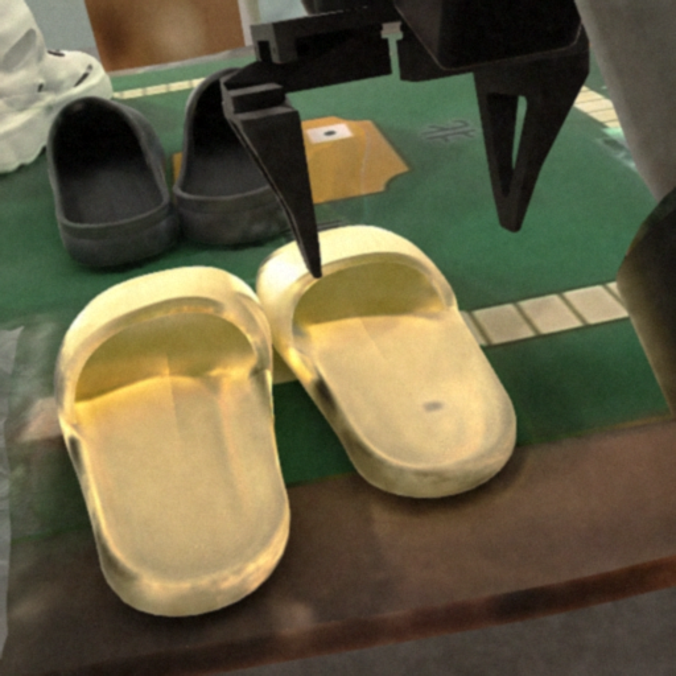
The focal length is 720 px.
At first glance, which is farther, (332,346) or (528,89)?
(332,346)

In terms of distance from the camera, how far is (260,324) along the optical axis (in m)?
0.400

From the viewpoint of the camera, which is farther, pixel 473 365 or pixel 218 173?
pixel 218 173

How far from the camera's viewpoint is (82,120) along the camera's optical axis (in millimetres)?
748

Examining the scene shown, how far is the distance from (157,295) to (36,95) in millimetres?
507

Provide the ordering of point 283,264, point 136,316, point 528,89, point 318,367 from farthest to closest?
point 283,264, point 318,367, point 136,316, point 528,89

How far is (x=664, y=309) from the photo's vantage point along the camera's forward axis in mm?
75

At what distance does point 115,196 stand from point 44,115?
265 mm

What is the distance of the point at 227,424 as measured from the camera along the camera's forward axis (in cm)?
37.4

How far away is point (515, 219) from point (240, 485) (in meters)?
0.175

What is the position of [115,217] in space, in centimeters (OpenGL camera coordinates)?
(-18.1, 9.8, -58.8)

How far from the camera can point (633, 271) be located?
80 millimetres

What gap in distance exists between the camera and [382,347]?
41.6 centimetres

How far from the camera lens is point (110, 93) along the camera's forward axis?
0.914 meters

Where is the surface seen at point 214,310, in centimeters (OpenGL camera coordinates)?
(-6.5, 1.4, -38.2)

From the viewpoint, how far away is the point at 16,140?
2.488ft

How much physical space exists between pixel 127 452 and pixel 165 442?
19 mm
